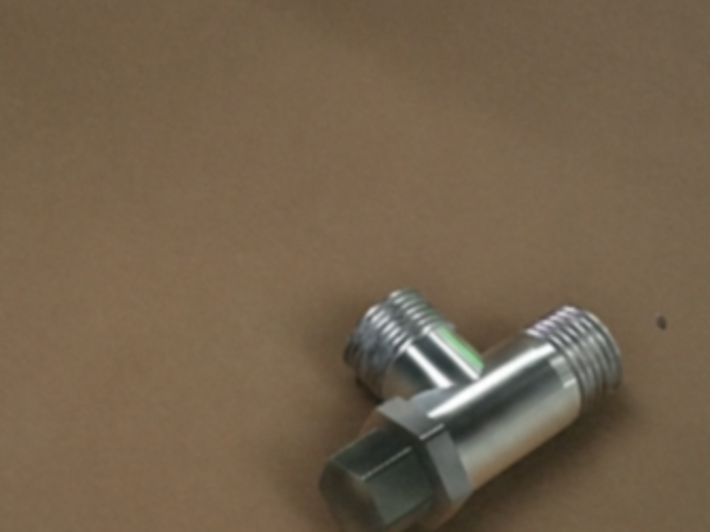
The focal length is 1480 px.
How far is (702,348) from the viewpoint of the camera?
11.50 inches

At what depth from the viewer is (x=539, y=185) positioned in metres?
0.310

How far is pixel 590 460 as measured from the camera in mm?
274

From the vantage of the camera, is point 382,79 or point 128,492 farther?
point 382,79

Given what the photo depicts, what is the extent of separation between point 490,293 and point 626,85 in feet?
0.217

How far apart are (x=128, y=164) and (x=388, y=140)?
0.179 ft

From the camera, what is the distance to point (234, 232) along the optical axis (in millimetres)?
292

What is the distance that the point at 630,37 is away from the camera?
338 millimetres

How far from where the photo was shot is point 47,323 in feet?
0.898

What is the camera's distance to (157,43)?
12.49 inches

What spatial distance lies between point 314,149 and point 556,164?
51 mm

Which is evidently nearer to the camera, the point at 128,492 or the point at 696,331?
the point at 128,492

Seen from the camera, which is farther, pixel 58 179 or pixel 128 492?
pixel 58 179

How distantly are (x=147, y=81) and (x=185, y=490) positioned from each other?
95 millimetres

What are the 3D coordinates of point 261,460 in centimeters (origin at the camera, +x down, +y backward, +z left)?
(3.5, -26.4, 1.7)

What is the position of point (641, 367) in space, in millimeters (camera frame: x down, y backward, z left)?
(20, -287, -55)

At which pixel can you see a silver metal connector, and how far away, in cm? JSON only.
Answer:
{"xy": [416, 361], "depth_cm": 25.9}

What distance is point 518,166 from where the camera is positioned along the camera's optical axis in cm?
31.2
